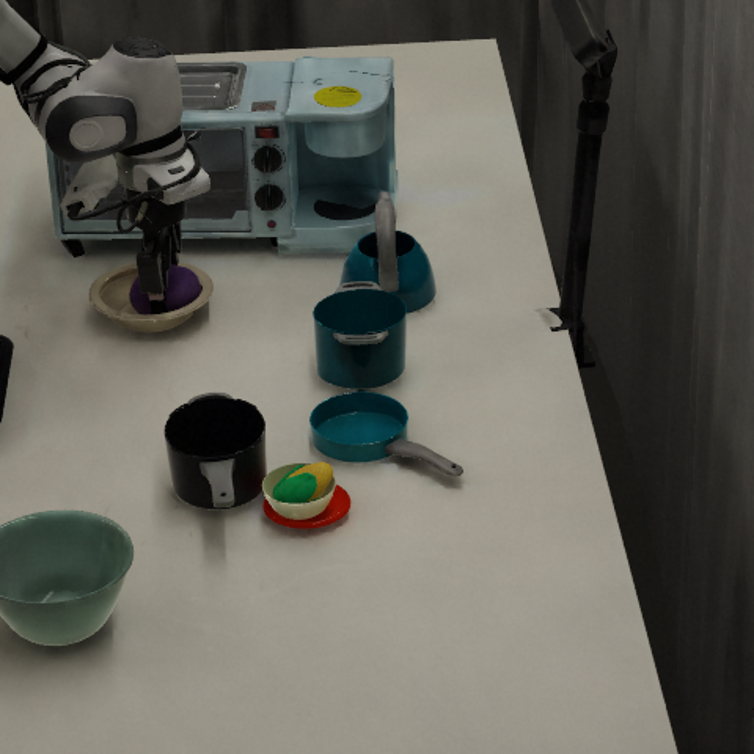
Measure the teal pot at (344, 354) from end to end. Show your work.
Real span ≈ 11.1 cm
Edges: (314, 335), (406, 335)
Apparent span = 406 - 314 = 92 px
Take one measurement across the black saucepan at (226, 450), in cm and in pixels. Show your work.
Real span ≈ 10.9 cm
Edges: (166, 453), (265, 449)
Apparent span = sqrt((265 - 166)^2 + (453 - 449)^2) = 99 px
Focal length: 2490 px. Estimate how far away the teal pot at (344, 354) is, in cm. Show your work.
Distance = focal length * real span / apparent span = 2490 * 11.1 / 92 = 300.4 cm
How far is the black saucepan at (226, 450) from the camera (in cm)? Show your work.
Distance = focal length * real span / apparent span = 2490 * 10.9 / 99 = 274.2 cm
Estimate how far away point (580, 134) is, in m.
2.989
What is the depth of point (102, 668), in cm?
254.6
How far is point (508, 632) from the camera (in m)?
2.563
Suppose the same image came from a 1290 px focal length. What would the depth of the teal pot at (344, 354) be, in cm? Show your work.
Distance = focal length * real span / apparent span = 1290 * 11.1 / 92 = 155.6 cm
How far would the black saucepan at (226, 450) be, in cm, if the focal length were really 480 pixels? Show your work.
Distance = focal length * real span / apparent span = 480 * 10.9 / 99 = 52.8 cm
